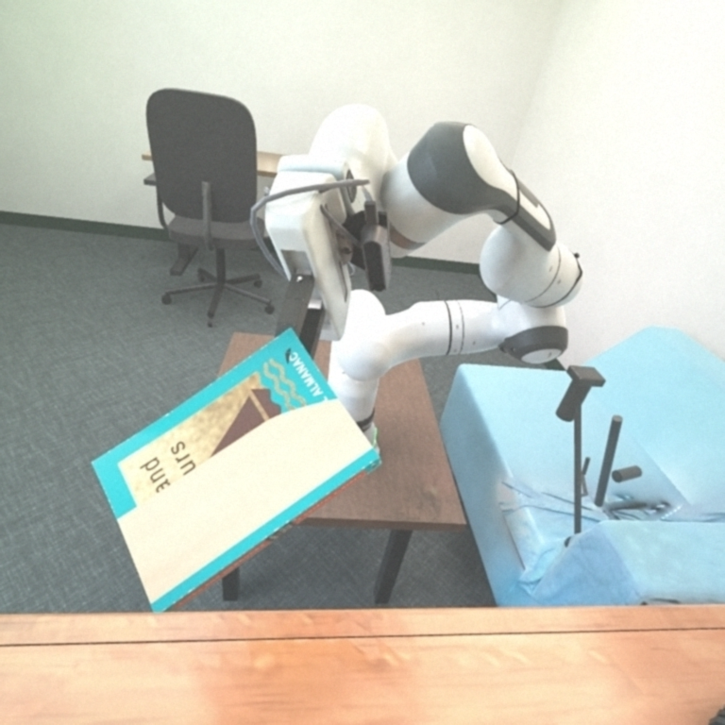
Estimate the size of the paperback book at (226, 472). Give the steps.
Real size ~ 19.6 cm
Edge pixels: (126, 541), (336, 397)
Size in pixels = sqrt((336 - 126)**2 + (541 - 397)**2) = 255 px
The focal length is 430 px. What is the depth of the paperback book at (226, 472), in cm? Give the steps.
Depth = focal length * real size / size in pixels = 430 * 19.6 / 255 = 33.1 cm
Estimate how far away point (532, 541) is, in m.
1.063
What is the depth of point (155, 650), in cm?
18.5
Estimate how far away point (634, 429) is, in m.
1.396
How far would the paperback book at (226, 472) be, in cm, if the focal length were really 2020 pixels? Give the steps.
Depth = focal length * real size / size in pixels = 2020 * 19.6 / 255 = 155.3 cm
